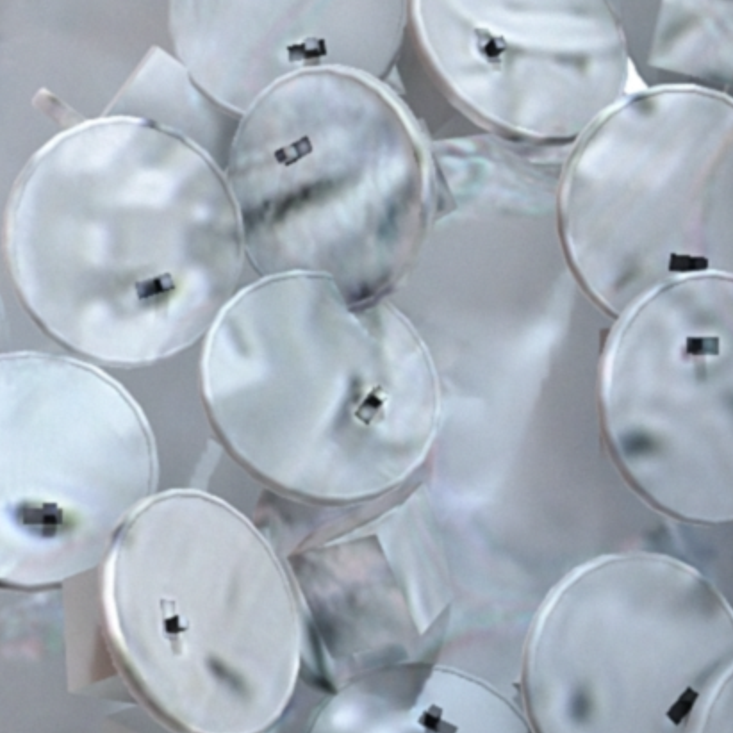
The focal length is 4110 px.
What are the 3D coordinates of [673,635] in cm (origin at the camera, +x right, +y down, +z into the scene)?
(3.9, 3.5, 52.9)

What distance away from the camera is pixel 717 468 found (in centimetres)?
52.6

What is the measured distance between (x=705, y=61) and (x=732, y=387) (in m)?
0.046

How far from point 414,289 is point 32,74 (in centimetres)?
6.9

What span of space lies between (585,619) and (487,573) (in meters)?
0.021

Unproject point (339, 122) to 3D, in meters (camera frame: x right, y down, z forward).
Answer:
(-0.003, -0.032, 0.536)

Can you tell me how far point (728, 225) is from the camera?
1.741 feet

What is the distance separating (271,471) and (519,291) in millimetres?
47

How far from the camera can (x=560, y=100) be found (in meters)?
0.538

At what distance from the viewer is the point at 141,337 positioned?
53.6 centimetres

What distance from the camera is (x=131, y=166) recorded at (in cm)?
53.7

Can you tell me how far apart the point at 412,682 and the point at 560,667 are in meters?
0.023

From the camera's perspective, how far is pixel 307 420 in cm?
53.0

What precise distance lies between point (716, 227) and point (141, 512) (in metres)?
0.084

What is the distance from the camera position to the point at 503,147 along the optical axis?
0.570 metres

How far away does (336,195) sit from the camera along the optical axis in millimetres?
538

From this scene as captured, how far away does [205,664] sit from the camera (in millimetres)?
511

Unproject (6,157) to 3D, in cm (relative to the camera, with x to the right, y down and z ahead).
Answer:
(-5.1, -2.9, 57.8)
